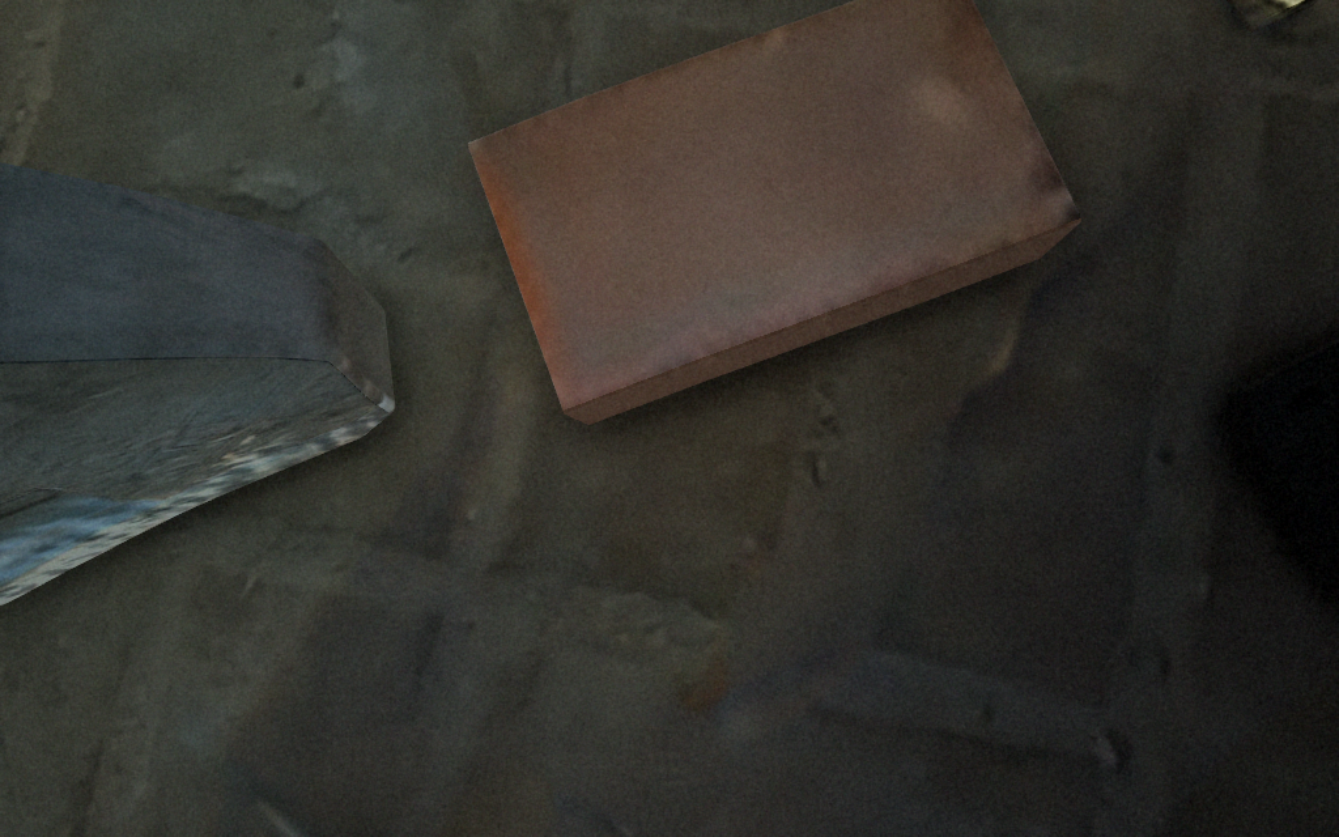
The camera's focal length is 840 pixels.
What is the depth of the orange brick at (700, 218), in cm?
22.8
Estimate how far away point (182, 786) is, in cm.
28.2
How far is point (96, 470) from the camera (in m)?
0.223
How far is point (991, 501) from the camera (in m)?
0.262
